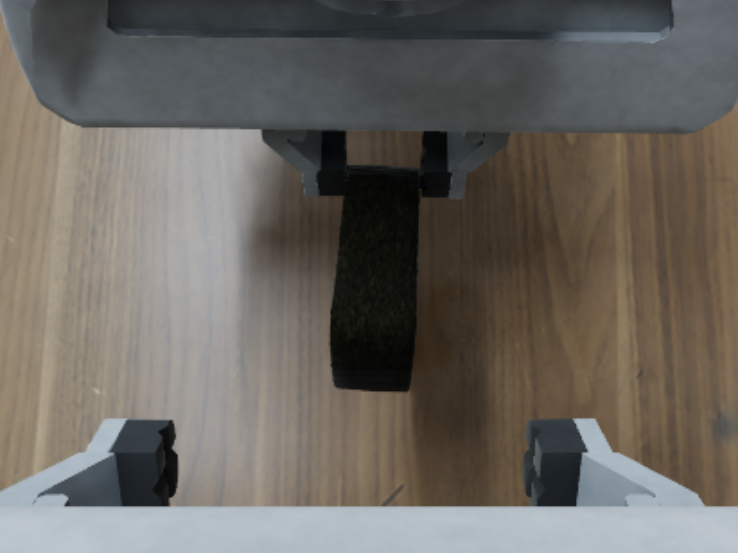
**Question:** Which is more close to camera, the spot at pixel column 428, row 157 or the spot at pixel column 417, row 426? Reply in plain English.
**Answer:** the spot at pixel column 428, row 157

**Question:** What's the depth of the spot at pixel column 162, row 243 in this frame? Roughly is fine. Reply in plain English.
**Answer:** 43 cm from the camera.

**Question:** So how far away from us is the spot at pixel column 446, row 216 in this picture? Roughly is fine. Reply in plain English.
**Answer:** 44 cm.

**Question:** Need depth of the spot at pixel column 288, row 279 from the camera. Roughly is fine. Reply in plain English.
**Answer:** Its depth is about 43 cm.

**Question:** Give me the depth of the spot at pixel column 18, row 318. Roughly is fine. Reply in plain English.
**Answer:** About 43 cm from the camera.

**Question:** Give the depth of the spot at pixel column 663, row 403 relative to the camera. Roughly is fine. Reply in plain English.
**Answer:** It's 42 cm away.

